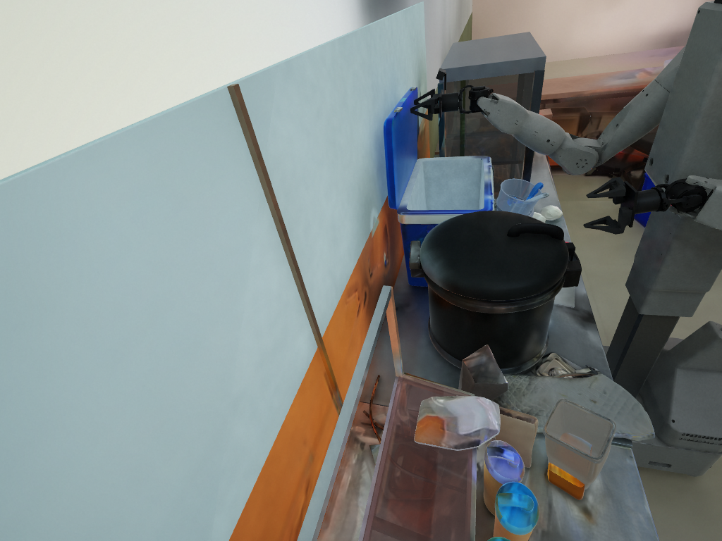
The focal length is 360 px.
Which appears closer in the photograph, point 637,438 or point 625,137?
point 637,438

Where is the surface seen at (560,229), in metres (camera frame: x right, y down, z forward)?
(0.523, -0.106, 0.936)

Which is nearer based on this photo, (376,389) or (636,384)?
(376,389)

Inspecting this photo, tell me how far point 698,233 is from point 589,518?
83.5 centimetres

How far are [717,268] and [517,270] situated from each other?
28.08 inches

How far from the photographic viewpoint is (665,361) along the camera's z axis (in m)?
1.458

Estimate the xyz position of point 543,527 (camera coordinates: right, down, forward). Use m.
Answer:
(0.396, 0.556, 0.772)

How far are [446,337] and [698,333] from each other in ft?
3.477

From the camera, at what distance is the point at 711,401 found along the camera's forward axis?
133.8 cm

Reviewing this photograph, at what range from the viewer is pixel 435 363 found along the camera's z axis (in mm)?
1154

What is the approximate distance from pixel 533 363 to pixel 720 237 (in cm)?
63.1

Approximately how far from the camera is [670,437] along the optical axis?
1370 millimetres

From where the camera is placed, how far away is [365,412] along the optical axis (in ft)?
3.335

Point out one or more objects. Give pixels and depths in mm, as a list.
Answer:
- purple-lidded bottle (510, 470): 670 mm
- translucent food container (573, 482): 799 mm
- dark packet (472, 378): 919 mm
- black rice cooker (467, 277): 893 mm
- shelf rack (422, 477): 657 mm
- plastic bag (457, 427): 714 mm

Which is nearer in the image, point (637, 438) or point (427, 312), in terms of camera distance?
point (637, 438)

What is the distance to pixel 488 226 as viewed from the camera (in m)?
1.028

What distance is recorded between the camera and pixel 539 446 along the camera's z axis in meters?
0.901

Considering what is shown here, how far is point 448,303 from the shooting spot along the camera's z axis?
3.229ft
